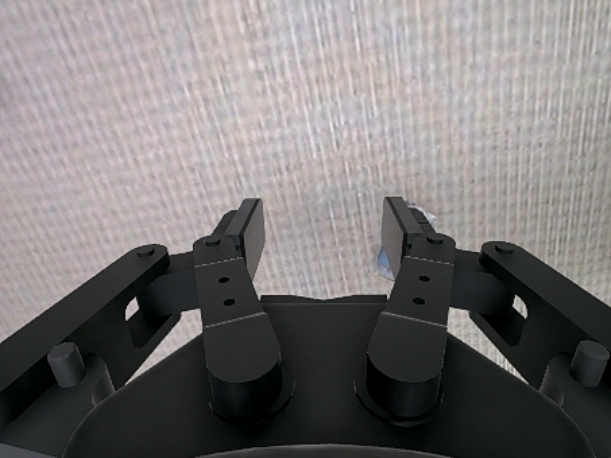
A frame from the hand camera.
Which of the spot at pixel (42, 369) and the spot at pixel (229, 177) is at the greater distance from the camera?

the spot at pixel (229, 177)

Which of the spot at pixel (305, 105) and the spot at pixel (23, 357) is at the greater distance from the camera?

the spot at pixel (305, 105)

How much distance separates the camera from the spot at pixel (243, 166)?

10.8 inches

